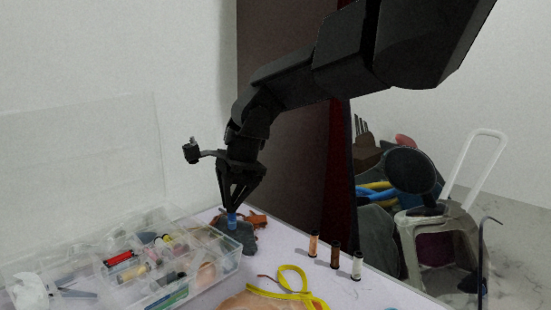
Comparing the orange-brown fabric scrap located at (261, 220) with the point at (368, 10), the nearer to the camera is the point at (368, 10).
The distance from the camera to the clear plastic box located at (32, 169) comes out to 56 cm.
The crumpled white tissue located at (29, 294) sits 50 cm from the camera.
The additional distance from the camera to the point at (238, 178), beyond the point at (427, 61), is 20 cm.
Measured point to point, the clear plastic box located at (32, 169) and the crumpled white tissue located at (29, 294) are 20 cm apart.
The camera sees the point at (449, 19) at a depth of 30 cm.
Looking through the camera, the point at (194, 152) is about 54 cm away.
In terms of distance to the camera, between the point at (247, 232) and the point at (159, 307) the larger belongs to the point at (247, 232).
